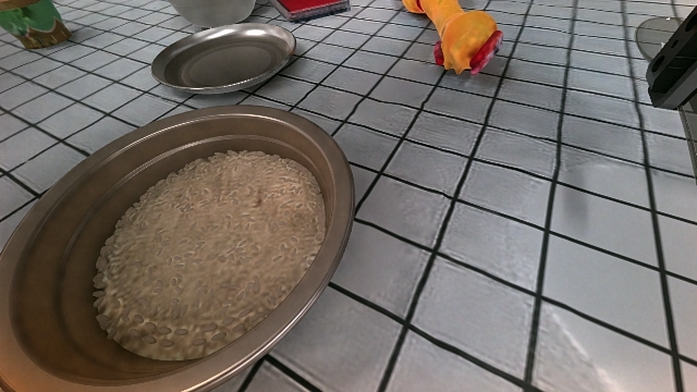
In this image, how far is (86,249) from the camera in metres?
0.118

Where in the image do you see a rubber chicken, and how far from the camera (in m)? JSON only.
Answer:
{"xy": [469, 40], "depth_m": 0.209}

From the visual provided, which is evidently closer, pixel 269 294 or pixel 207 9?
pixel 269 294

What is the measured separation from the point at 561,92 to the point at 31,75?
51.6 centimetres

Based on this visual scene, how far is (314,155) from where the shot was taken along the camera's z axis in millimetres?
131

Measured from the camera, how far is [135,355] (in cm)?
9.7

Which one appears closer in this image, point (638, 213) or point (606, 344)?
point (606, 344)

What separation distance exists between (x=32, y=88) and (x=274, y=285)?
0.357 m

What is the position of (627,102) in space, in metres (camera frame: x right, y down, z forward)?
(0.212, -0.071, 0.203)

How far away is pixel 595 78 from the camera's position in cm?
22.5

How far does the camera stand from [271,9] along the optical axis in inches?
14.66

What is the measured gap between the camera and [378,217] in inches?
5.96

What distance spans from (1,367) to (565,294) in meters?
0.200

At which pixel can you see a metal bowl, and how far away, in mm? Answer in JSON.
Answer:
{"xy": [36, 260], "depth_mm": 101}

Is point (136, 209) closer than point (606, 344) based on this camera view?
No

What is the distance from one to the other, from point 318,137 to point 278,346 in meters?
0.094

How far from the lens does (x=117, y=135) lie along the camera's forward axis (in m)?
0.212

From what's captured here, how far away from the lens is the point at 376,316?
0.119 meters

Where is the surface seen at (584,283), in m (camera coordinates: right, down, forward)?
(0.109, 0.040, 0.123)

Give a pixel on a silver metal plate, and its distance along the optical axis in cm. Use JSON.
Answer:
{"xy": [265, 54], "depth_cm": 28.5}
